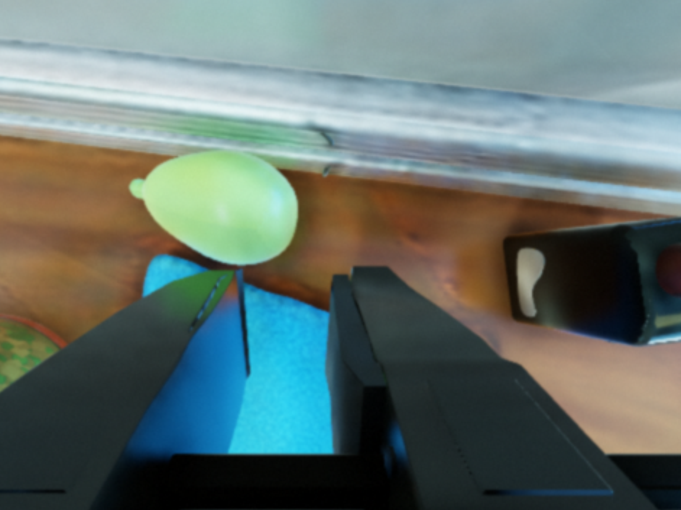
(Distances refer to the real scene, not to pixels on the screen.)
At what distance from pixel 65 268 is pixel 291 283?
2.79 inches

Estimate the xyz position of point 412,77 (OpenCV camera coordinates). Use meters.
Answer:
(0.012, -0.032, 0.065)

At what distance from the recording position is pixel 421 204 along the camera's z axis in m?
0.109

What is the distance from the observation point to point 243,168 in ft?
0.252

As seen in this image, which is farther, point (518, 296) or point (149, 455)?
point (518, 296)

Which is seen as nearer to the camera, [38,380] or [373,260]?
[38,380]

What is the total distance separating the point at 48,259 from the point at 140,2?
3.51 inches

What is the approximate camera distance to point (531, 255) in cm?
9.5

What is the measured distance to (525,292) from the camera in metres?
0.100

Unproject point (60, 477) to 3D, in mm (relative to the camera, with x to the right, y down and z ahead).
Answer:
(-20, 16, 23)

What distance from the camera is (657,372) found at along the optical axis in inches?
4.37

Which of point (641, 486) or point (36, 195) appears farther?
point (36, 195)

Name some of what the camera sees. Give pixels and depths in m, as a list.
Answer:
- small black bottle (573, 282): 0.081 m
- lime-green toy (220, 205): 0.074 m

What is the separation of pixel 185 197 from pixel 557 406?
0.239ft

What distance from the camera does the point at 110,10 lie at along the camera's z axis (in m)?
0.054

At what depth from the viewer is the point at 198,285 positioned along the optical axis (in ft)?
0.184

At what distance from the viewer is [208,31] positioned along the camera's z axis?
5.7 cm

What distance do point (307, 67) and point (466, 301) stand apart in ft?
0.257
